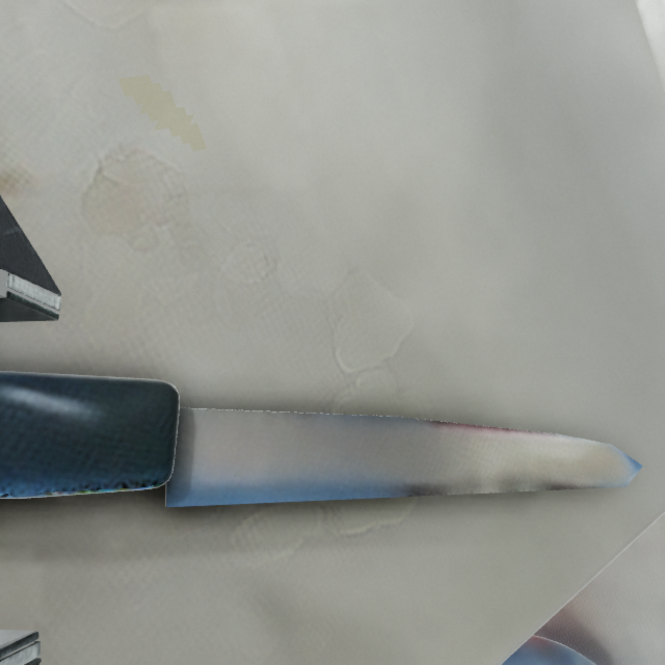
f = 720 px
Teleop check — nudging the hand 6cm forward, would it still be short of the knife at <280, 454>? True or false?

True

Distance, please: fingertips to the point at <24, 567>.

The point at <24, 567> sits 7.6cm from the gripper's fingertips.

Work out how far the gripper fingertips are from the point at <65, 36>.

From the end effector fingertips to the point at <65, 36> it is 16.3cm.

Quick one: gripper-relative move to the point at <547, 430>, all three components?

The arm brings its fingertips to the point at <547, 430> by translating the gripper 15.3cm to the right, 1.8cm up and 22.0cm forward.

